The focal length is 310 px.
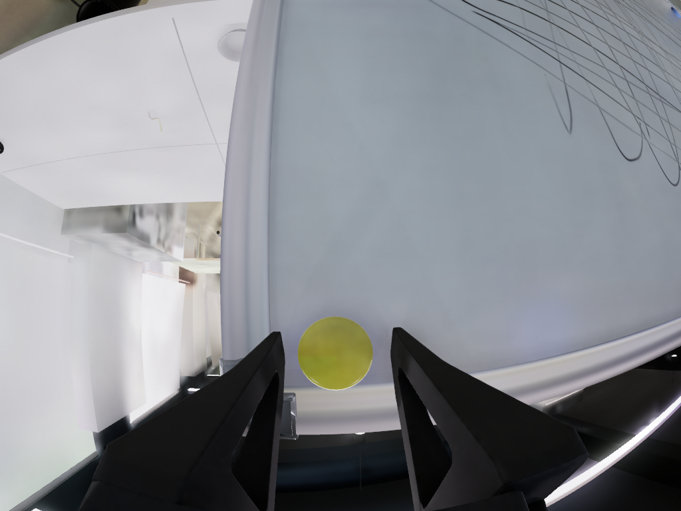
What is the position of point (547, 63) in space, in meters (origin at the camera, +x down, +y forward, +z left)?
(-0.123, 0.144, -0.133)

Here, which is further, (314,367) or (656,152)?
(656,152)

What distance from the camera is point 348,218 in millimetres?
124

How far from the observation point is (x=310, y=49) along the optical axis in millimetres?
138

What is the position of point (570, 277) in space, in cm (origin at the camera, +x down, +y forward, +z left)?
(1.1, 12.2, -11.0)

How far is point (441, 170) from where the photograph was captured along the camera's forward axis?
0.421 ft

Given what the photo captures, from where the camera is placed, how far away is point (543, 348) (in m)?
0.117

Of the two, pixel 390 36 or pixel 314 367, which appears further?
pixel 390 36

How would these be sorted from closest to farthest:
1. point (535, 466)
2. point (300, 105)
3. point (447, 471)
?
1. point (535, 466)
2. point (447, 471)
3. point (300, 105)

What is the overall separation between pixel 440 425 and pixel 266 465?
0.181 ft

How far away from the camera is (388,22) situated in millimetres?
143

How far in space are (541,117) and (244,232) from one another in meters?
0.163

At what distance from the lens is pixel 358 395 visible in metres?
0.111

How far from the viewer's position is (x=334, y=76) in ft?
0.442

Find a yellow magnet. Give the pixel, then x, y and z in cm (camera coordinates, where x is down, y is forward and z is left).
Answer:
[348,350], at (3.4, 10.8, -0.3)

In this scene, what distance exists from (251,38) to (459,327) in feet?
0.565

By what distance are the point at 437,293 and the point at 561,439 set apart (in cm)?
8.4

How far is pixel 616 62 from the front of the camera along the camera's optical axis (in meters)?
0.151
